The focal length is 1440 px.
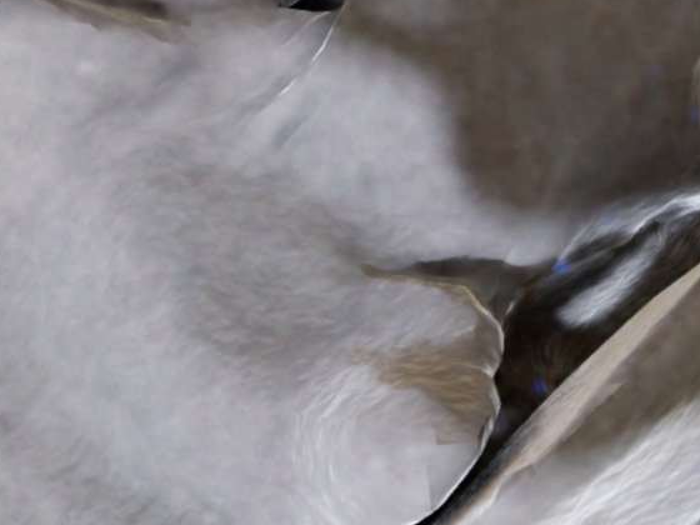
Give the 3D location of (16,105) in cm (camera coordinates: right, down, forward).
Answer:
(-2.6, -1.2, 11.0)

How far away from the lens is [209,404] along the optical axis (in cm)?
9.8

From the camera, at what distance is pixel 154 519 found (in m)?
0.099

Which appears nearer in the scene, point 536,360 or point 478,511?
point 478,511

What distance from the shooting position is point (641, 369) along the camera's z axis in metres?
0.070

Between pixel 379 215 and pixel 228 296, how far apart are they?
0.014 m

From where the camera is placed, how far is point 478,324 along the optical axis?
0.306 feet

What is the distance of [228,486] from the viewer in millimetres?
96

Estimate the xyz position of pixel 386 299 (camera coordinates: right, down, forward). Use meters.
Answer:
(0.003, 0.003, 0.102)

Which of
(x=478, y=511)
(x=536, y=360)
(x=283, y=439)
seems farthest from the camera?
(x=536, y=360)

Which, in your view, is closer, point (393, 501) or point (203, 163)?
point (393, 501)

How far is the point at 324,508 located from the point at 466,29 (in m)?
0.036

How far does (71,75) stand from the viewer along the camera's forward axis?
10.9 cm

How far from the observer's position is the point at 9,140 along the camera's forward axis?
11.2 cm

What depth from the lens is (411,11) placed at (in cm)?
10.4

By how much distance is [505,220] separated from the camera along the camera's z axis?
4.09 inches

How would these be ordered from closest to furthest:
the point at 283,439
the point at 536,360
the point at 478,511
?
the point at 478,511, the point at 283,439, the point at 536,360

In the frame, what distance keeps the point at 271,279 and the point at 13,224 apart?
0.077 ft

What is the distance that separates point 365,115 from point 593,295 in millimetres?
38

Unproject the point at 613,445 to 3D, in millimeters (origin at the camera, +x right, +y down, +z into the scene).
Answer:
(13, 9, 70)
